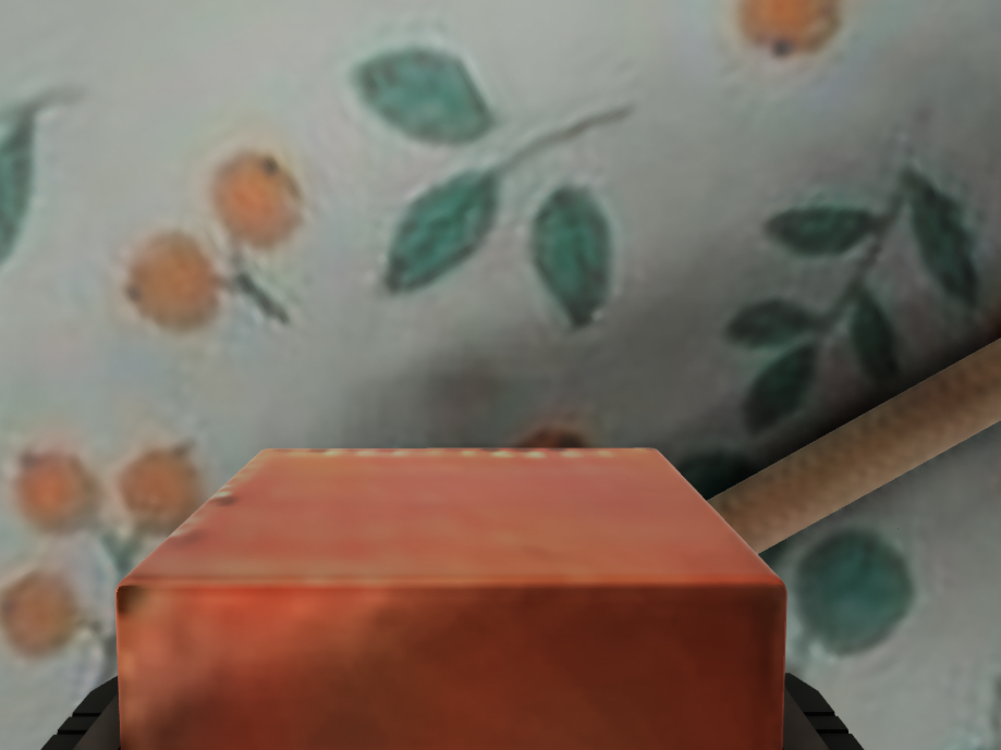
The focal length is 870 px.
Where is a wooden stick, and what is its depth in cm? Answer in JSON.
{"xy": [896, 428], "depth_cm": 20.3}
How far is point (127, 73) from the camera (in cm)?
21.2
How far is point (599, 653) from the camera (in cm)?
9.4
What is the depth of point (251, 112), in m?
0.213
